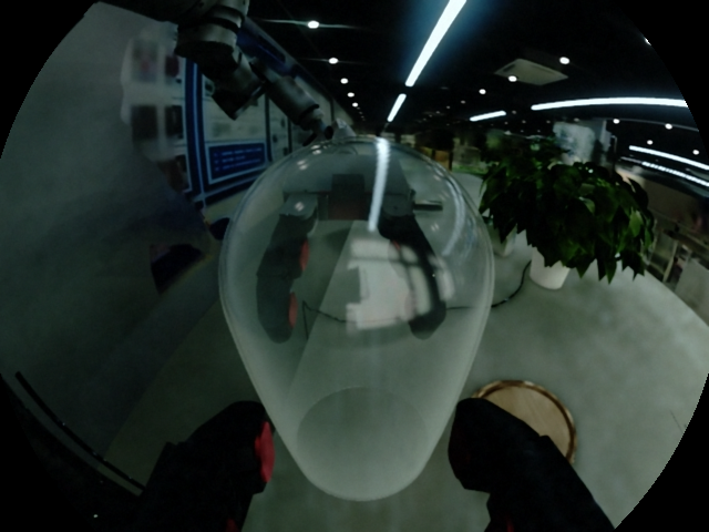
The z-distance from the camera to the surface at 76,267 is 24.2 inches.
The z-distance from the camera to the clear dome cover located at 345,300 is 2.8 inches.
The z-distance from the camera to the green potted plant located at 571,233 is 12.8 inches.
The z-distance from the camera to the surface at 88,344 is 25.3 inches.
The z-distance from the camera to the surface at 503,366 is 12.7 inches.
